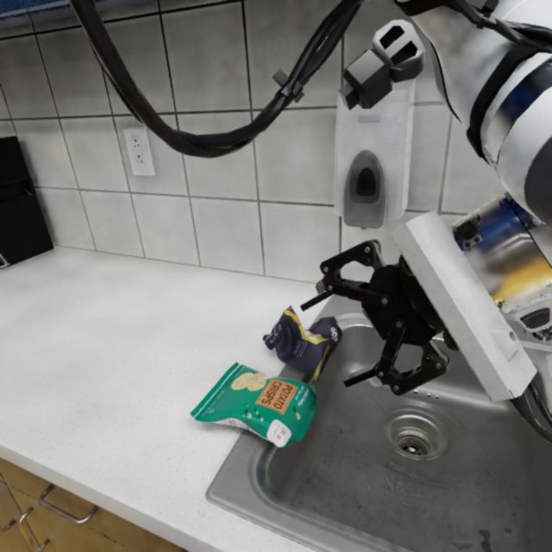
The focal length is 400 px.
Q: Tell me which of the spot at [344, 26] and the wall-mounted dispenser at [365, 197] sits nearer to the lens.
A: the spot at [344, 26]
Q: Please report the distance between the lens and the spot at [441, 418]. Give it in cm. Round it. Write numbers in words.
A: seventy-four centimetres
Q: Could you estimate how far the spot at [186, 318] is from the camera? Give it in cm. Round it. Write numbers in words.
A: eighty-seven centimetres
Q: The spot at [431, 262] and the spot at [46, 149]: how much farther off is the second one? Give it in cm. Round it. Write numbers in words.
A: ninety-one centimetres
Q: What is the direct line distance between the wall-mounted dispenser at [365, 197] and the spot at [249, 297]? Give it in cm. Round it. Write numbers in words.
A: thirty-seven centimetres
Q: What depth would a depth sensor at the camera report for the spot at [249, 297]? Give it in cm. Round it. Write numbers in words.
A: ninety-four centimetres
